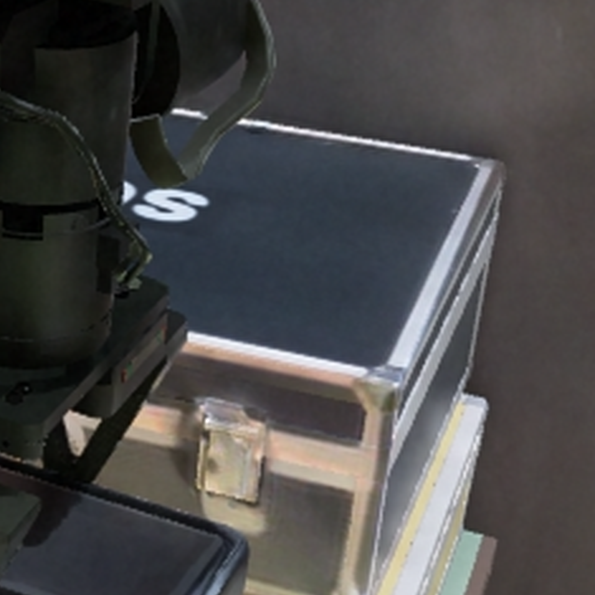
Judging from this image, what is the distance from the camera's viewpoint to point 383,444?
57.4 cm

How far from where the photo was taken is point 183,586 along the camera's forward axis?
1.587 ft

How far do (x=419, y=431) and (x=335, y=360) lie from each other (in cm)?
10.6

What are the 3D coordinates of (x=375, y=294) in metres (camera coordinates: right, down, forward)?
(0.035, -0.001, 0.636)

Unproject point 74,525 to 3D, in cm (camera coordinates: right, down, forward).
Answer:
(-8.0, 8.2, 50.8)

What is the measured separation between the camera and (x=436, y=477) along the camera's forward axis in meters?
0.745

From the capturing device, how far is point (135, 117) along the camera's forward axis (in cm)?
46.1

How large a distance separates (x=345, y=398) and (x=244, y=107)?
14.1cm

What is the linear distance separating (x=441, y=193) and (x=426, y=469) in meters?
0.142

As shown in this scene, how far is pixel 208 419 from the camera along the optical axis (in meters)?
0.585

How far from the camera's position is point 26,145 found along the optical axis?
0.400 metres

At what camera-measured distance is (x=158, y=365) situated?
0.509m

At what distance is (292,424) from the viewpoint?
0.583 meters

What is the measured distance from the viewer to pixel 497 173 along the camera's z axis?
77.5 cm

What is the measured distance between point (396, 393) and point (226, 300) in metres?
0.096

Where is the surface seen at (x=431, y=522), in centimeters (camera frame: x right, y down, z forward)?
(6.6, 11.1, 70.4)
